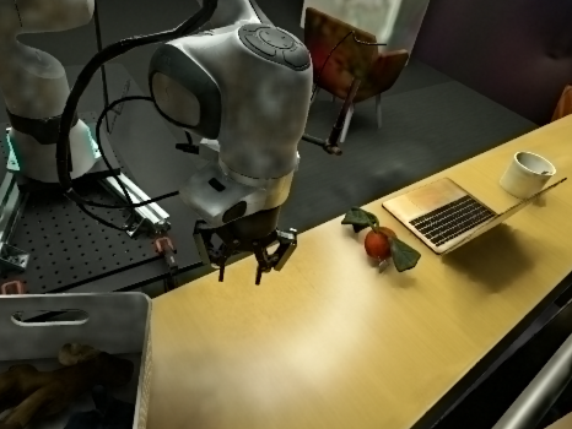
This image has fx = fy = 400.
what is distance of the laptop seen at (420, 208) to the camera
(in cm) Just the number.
109.2
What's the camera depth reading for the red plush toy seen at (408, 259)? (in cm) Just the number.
86.7
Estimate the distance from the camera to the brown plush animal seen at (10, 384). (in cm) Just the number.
56.0
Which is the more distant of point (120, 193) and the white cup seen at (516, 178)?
white cup seen at (516, 178)
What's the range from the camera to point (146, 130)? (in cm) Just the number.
117.7
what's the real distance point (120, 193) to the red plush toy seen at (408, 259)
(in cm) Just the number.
64.9
